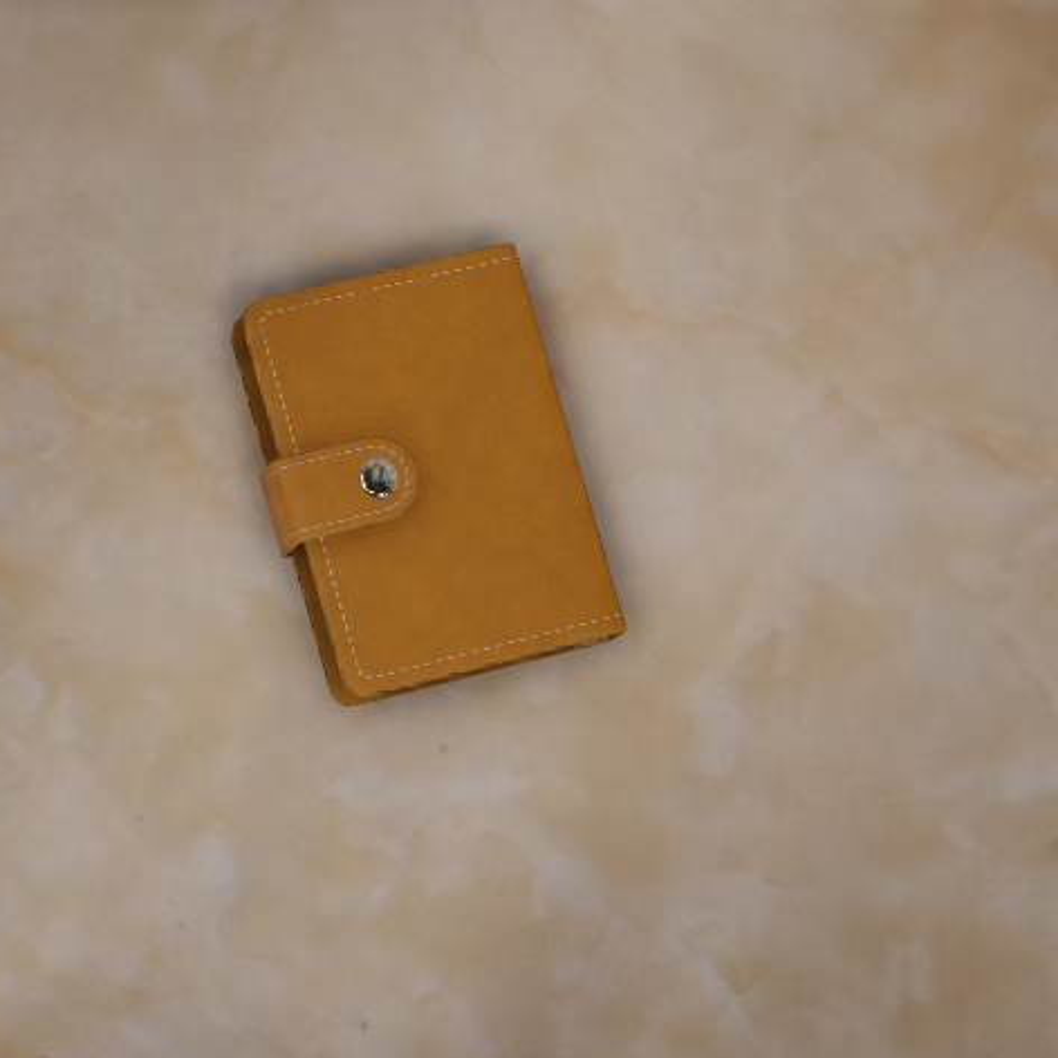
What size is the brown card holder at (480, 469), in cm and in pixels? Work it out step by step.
True size ≈ 10.4 cm
Edge pixels: (363, 275), (477, 674)
Size in pixels = √((477 - 363)² + (674 - 275)²) = 415 px
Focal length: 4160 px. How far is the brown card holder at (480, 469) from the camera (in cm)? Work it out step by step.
Depth = focal length · true size / size in pixels = 4160 · 10.4 / 415 = 104.3 cm
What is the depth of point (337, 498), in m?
1.029
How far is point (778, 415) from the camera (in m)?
1.081
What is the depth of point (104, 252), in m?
1.052
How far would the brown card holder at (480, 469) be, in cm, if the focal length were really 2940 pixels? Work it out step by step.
Depth = focal length · true size / size in pixels = 2940 · 10.4 / 415 = 73.7 cm
